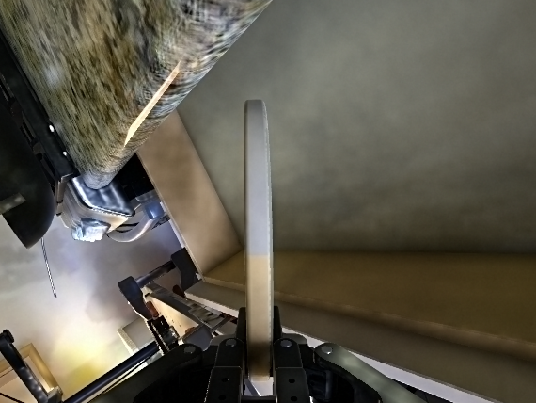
For the fingers to point straight at the dark pan at <3, 169>, how much horizontal and vertical travel is needed? (in inches) Round it. Say it as you would aloud.
Left: twelve inches and up: three inches.
What's the remaining forward stroke to the dark pan at <3, 169>? (in inches) Round it. Say it as you would aloud.
Nine inches.
